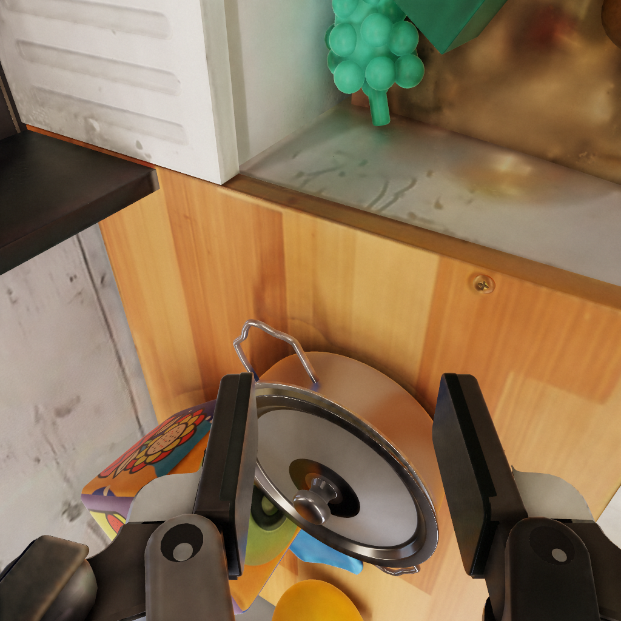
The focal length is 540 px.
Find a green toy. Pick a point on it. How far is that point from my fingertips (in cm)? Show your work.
Where the fingertips would meet: at (345, 401), depth ≈ 13.0 cm
Green toy: at (377, 39), depth ≈ 21.5 cm
Forward = object depth - fingertip depth = 21.5 - 13.0 = 8.5 cm
Right of the fingertips ≈ 1.8 cm
Down from the fingertips ≈ -13.1 cm
Total distance = √(forward² + right² + down²) = √(8.5² + 1.8² + (-13.1)²) = 15.7 cm
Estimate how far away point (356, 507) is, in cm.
21.7
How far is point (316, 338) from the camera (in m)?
0.227
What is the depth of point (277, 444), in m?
0.226
